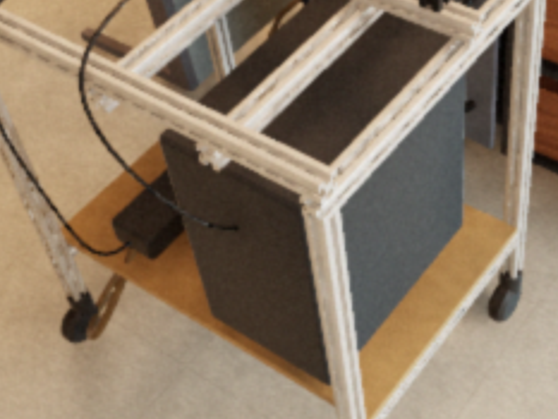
Relative to the camera, is point [245, 159] farther off than point [34, 254]? Answer yes or no.
No.
Depth ordering question: point [77, 17] in front of point [542, 214] relative to the camera? Answer yes or no.
No.
Does point [343, 73] appear closer to the camera than point [94, 288] in this picture? Answer yes or no.
Yes.
What's the camera's distance to point [250, 113], in metres?
0.78 metres.
